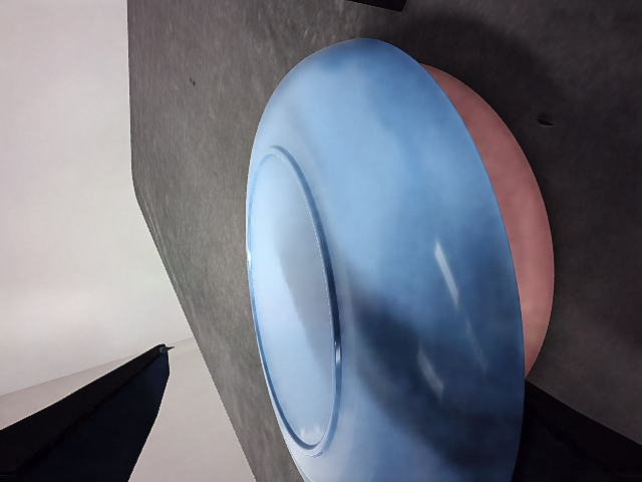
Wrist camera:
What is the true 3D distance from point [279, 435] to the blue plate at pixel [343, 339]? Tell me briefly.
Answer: Roughly 329 mm.
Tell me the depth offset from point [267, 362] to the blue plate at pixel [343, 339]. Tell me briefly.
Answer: Approximately -96 mm.
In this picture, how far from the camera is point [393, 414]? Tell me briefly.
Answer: 96 mm from the camera.
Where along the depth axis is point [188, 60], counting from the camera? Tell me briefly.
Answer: 423 mm from the camera.
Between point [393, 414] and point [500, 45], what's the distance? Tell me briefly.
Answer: Close to 140 mm.
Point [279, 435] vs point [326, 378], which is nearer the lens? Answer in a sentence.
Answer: That would be point [326, 378].
